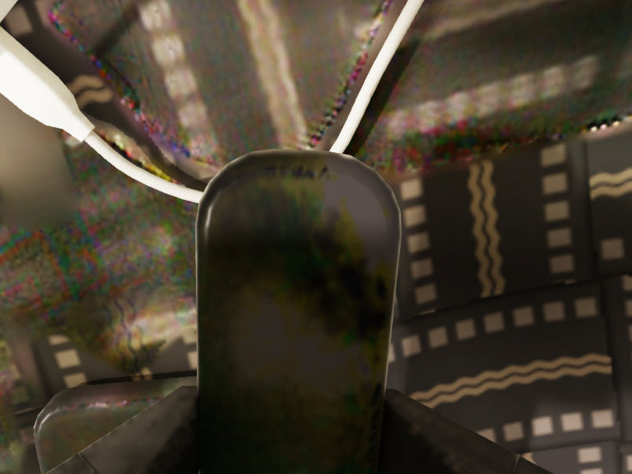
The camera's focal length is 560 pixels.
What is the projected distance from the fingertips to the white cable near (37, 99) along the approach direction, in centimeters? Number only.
3.9
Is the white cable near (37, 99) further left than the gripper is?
Yes.
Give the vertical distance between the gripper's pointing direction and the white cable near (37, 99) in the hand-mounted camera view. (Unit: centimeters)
up: 5.9
